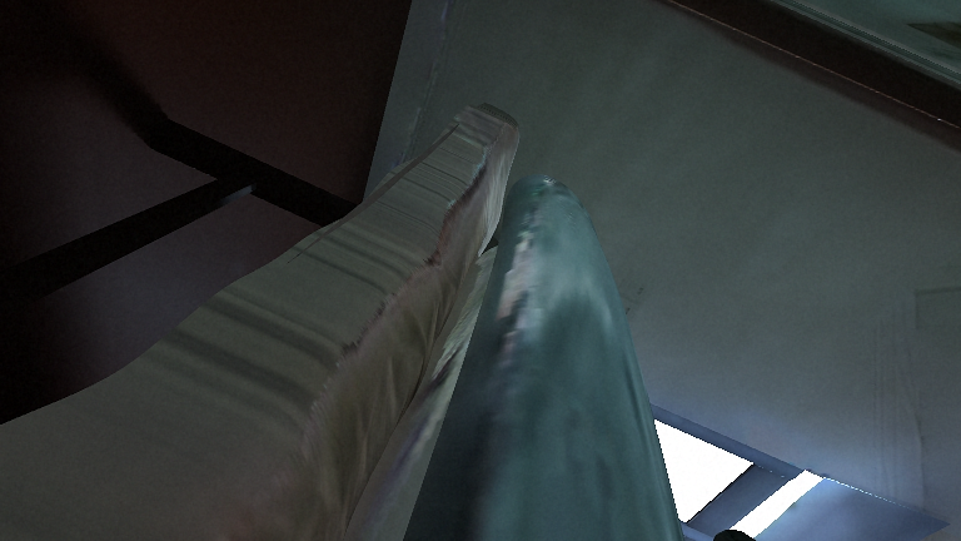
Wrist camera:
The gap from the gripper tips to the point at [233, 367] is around 0.10 m.
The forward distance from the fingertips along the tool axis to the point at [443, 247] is 0.21 m.
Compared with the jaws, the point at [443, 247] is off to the left.
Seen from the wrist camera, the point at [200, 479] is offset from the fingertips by 0.06 m left.
